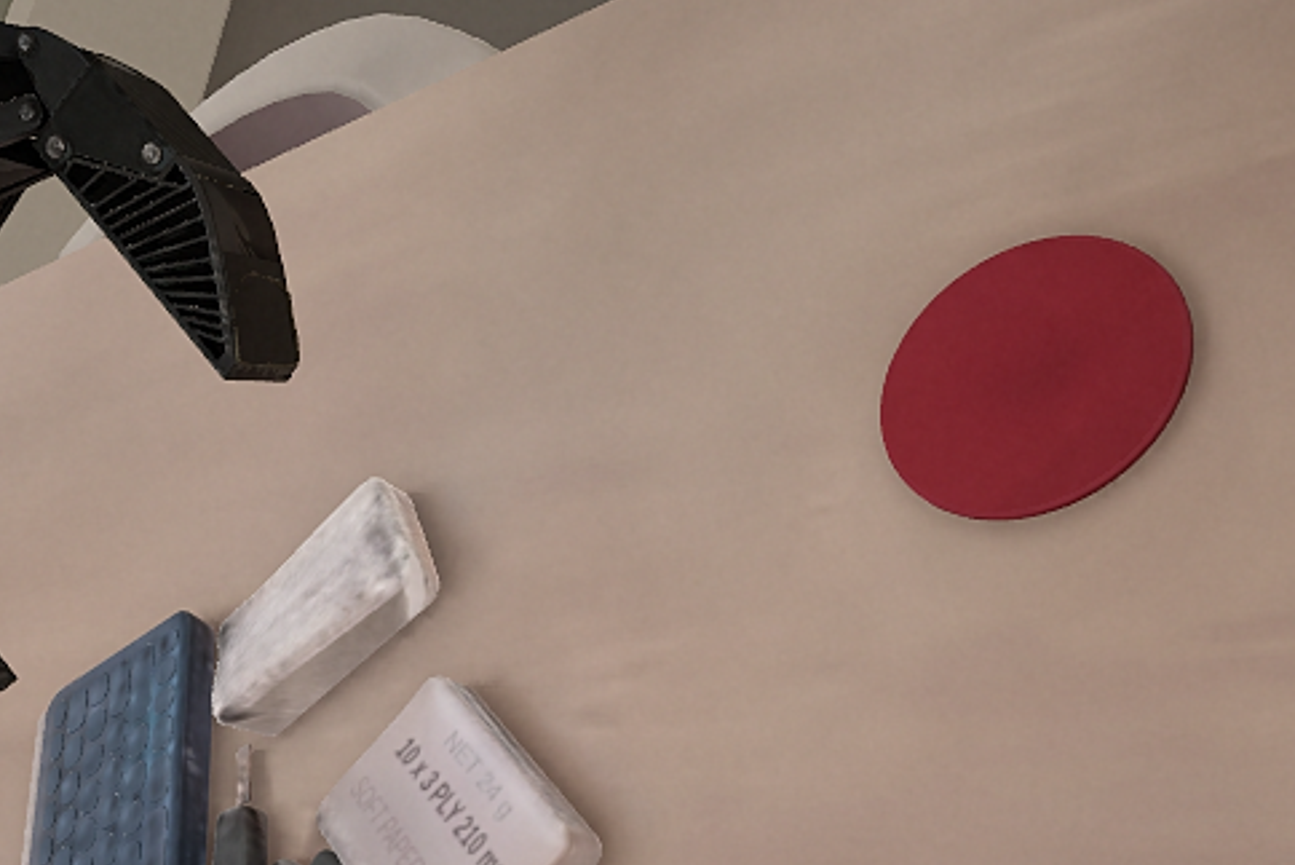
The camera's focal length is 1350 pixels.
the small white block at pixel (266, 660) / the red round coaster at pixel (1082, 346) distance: 12.7 in.
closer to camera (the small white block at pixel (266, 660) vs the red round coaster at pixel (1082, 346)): The red round coaster.
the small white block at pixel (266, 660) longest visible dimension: 4.5 in.
